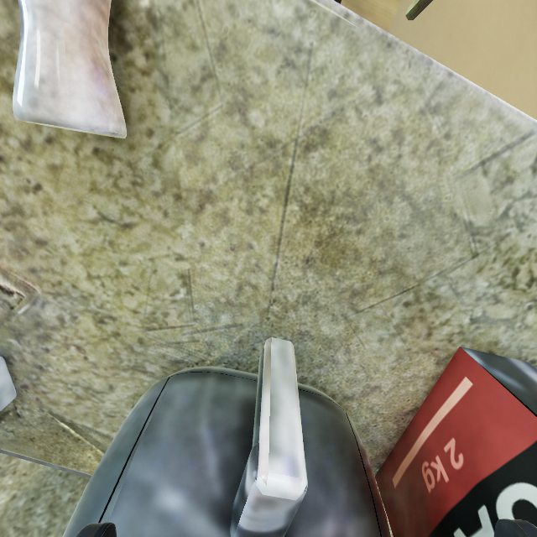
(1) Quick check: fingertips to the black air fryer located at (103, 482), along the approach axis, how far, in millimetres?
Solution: 107 millimeters
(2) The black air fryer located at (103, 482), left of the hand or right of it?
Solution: left
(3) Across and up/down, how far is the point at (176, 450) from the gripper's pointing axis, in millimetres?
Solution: left by 78 millimeters, down by 93 millimeters
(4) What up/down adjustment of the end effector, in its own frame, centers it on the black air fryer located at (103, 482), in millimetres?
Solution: down by 112 millimeters
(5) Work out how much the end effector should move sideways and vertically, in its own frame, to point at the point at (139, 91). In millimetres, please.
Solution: left by 111 millimeters, up by 181 millimeters
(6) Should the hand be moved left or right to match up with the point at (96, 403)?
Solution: left
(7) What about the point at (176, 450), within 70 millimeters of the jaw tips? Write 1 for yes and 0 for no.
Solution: 0
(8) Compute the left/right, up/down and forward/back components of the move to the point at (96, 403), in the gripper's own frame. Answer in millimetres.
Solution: left by 230 millimeters, down by 150 millimeters, forward by 252 millimeters
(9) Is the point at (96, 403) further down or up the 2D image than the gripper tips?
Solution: up
